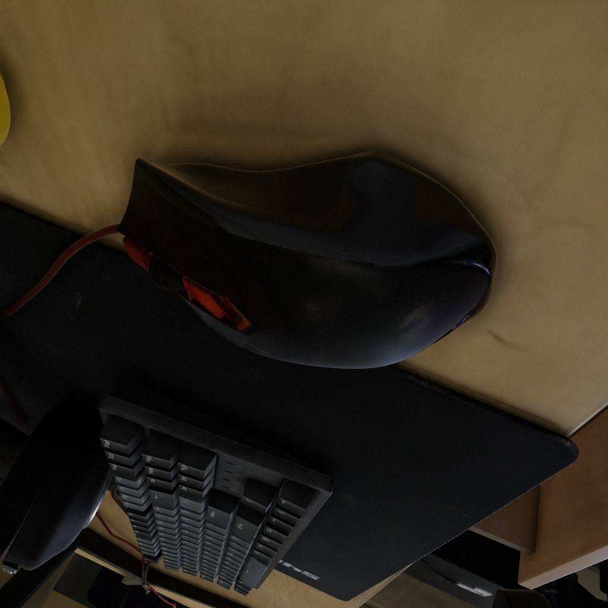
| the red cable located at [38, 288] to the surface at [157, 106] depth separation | 9.3 centimeters |
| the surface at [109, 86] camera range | 15.3 centimeters |
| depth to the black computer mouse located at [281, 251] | 12.8 centimeters |
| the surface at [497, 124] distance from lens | 11.9 centimeters |
